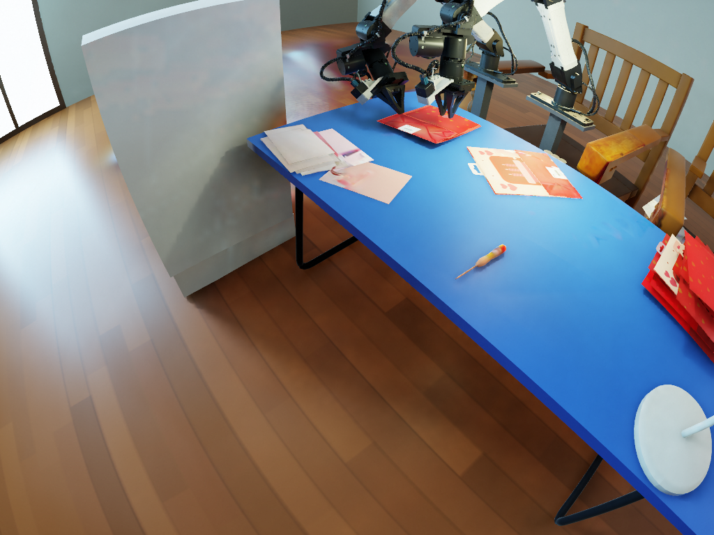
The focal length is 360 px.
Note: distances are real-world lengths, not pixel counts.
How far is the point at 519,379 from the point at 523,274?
0.579 ft

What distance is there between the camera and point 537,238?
0.583 metres

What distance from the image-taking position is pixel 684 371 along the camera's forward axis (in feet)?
1.277

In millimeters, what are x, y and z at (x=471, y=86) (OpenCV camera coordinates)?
(263, -416, 715)

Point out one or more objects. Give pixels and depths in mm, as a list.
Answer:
- red gift bag (431, 127): 824 mm
- off-white rectangular card (309, 145): 755 mm
- armchair (633, 143): 834 mm
- desk lamp (678, 460): 281 mm
- cream-and-red gift bag (512, 173): 722 mm

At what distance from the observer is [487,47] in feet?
2.966

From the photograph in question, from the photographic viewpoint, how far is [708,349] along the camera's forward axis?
1.330ft

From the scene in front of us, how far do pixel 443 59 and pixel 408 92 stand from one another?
0.366 metres

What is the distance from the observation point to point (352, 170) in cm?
69.8

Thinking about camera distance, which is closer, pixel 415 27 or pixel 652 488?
pixel 652 488

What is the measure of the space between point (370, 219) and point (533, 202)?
34.7 centimetres

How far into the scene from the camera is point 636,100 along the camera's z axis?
3.583 ft

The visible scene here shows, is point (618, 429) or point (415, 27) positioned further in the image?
point (415, 27)

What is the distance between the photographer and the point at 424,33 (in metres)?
0.613

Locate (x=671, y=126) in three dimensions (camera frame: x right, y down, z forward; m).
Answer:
(1.287, -0.579, 0.975)

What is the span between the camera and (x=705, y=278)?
41.5 centimetres

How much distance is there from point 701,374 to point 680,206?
488 millimetres

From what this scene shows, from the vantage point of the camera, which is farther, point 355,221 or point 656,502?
point 355,221
